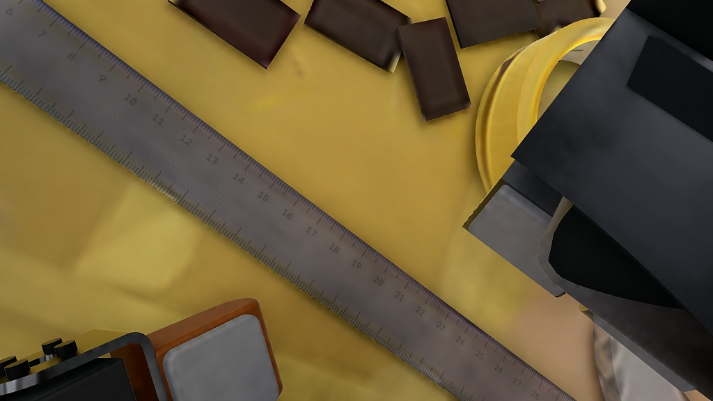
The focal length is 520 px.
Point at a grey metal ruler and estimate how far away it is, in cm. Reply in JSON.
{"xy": [322, 270], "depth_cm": 17.7}
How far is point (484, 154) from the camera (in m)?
0.199
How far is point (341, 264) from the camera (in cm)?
18.0
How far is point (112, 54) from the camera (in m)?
0.160
